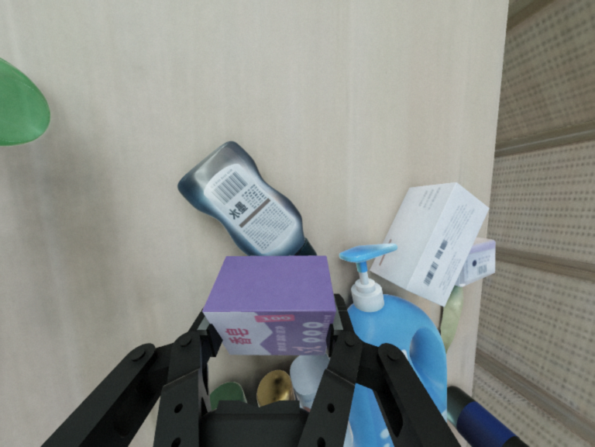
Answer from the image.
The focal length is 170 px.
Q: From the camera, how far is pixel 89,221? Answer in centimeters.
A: 14.8
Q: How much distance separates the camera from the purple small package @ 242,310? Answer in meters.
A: 0.089
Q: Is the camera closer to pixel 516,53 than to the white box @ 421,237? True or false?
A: False.
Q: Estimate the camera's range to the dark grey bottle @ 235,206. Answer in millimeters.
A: 143
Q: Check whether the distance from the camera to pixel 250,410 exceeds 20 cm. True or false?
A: False.
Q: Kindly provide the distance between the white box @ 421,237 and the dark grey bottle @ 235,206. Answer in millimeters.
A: 193
